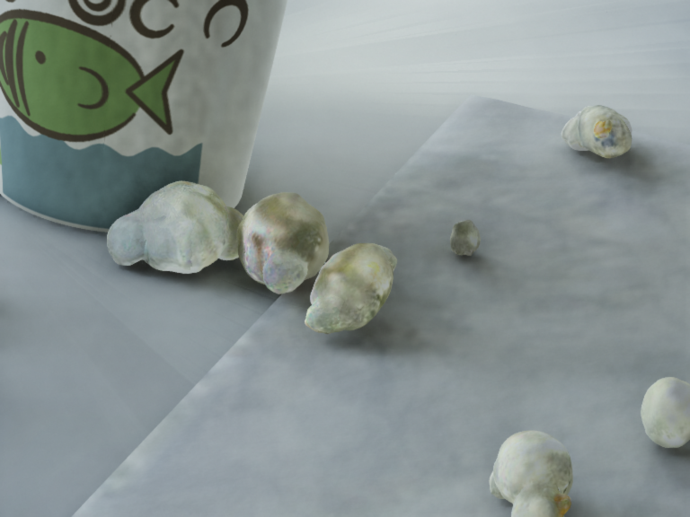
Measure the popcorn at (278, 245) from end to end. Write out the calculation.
Physical size ≈ 2.0 cm
Endpoints: (252, 278), (311, 206)
Apparent size = √((311 - 252)² + (278 - 206)²) = 93 px
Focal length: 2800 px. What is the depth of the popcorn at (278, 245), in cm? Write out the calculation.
Distance = focal length × physical size / apparent size = 2800 × 2.0 / 93 = 60.2 cm
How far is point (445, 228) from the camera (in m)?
0.637
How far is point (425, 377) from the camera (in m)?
0.571
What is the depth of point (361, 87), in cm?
71.4
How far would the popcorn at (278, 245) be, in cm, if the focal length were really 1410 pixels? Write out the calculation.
Distance = focal length × physical size / apparent size = 1410 × 2.0 / 93 = 30.3 cm
